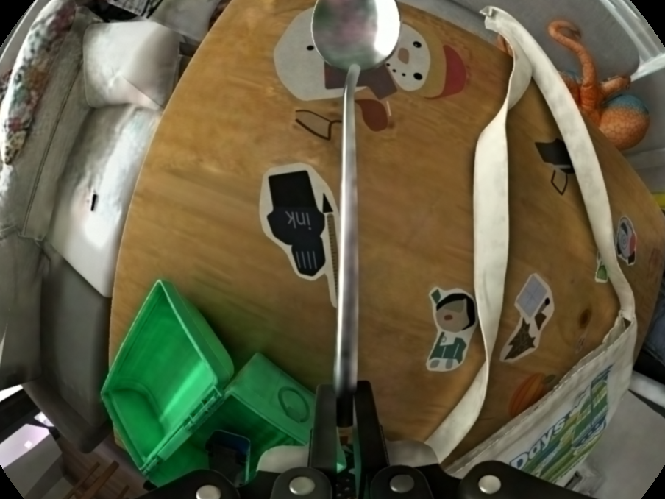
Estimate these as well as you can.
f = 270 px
depth at the white pillow at column 150, row 50	613 mm.
camera depth of the teaspoon at column 360, row 8	73 mm.
the tote bag at column 565, row 436 depth estimate	177 mm.
point column 393, row 112 observed depth	158 mm.
farther of point column 195, row 77 and point column 457, row 15	Point column 457, row 15.
point column 574, row 374 depth estimate	160 mm.
